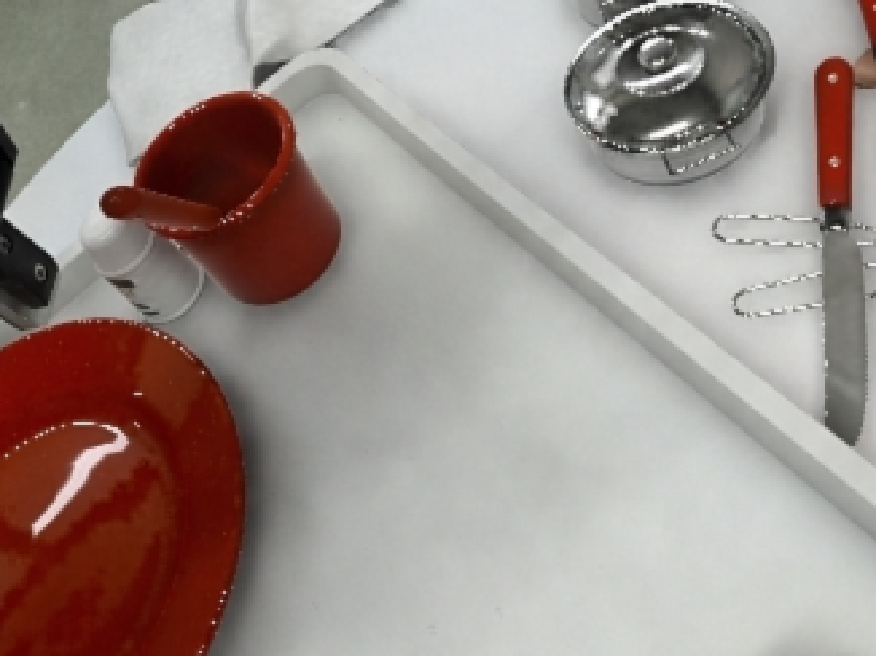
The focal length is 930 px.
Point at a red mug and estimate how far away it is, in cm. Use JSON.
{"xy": [240, 151], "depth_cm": 51.7}
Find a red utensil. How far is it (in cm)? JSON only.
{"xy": [157, 211], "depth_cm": 38.1}
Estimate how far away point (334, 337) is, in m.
0.484
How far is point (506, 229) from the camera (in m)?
0.474
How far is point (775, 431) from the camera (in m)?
0.360
